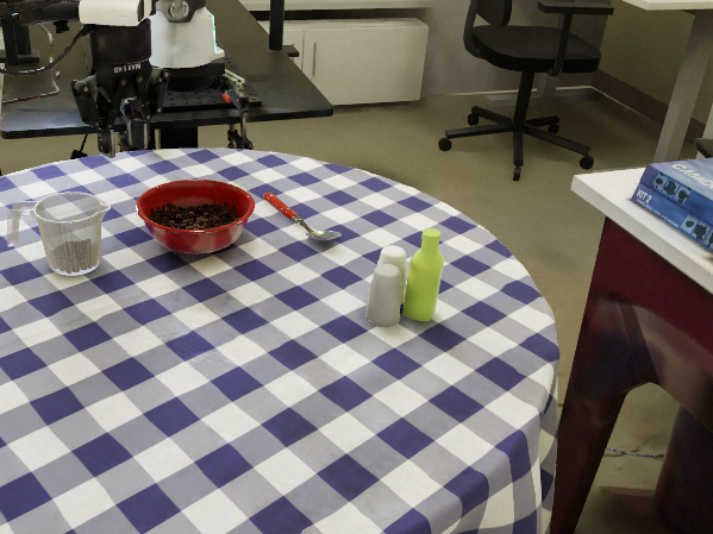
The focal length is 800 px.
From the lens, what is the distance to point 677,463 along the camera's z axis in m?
1.666

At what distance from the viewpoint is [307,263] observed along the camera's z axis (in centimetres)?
109.1

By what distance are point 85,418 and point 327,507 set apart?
266mm

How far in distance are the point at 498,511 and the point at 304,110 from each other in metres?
0.913

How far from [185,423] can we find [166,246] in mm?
337

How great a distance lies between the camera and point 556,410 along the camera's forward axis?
3.485 ft

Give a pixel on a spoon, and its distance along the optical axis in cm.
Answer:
(321,237), 111.3 cm

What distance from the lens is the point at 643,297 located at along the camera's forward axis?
131.0 centimetres

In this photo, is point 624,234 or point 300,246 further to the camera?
point 624,234

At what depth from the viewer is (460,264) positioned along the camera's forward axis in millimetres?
1120

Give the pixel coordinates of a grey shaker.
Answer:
[377, 305]

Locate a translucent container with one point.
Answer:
(57, 217)

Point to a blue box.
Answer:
(648, 198)

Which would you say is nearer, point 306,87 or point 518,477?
point 518,477

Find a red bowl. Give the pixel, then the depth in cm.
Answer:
(221, 237), 106.1 cm

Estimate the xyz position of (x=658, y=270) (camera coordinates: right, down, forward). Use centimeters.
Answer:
(47.4, 0.5, 126.8)

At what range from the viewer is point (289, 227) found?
3.852 ft

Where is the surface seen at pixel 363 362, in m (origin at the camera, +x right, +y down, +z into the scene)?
(0.008, 0.109, 0.915)

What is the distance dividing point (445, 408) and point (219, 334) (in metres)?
0.278

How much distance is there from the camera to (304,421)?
2.702 ft

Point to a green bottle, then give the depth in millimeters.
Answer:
(427, 259), 950 millimeters

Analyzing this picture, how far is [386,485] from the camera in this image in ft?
2.488

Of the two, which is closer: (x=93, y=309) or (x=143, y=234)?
(x=93, y=309)
